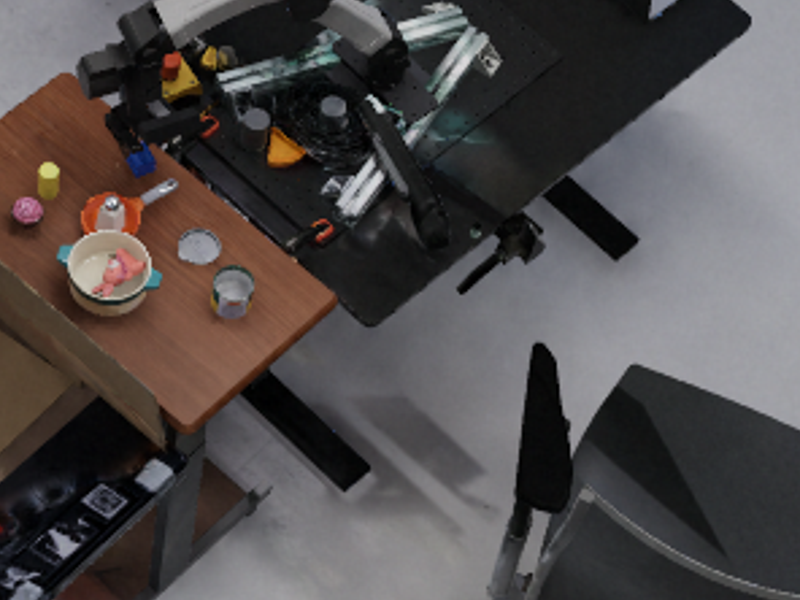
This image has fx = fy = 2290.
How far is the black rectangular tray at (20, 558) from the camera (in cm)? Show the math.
Actual size ≈ 18.5 cm
Edge pixels: (0, 484), (81, 573)
Size in the image = √((81 − 0)² + (573 − 484)²) = 120 px
Distance = focal length × actual size / size in the image = 2290 × 18.5 / 120 = 353.0 cm
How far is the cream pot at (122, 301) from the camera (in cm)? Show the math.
Actual size ≈ 13.6 cm
Edge pixels: (70, 290), (148, 254)
Size in the image = √((148 − 70)² + (290 − 254)²) = 86 px
Distance = focal length × actual size / size in the image = 2290 × 13.6 / 86 = 362.1 cm
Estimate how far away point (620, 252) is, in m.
4.642
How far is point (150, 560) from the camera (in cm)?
409.6
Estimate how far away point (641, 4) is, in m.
4.037
